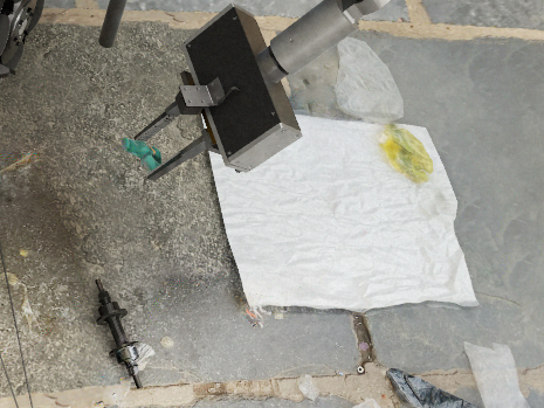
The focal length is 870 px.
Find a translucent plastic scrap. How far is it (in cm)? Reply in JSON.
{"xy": [380, 103], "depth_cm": 136.2}
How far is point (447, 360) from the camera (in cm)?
124.2
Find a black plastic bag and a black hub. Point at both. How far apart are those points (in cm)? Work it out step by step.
Black plastic bag: pixel (411, 386), depth ≈ 120.3 cm
Black hub: pixel (118, 333), depth ≈ 109.6 cm
Offset in the image plane ≈ 40.9 cm
Depth offset = 120.3 - 109.6 = 10.7 cm
Total distance = √(offset in the image plane² + depth offset²) = √(40.9² + 10.7²) = 42.3 cm
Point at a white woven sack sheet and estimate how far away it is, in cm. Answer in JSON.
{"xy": [346, 223], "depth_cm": 127.7}
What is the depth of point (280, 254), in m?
1.219
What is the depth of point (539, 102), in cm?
148.7
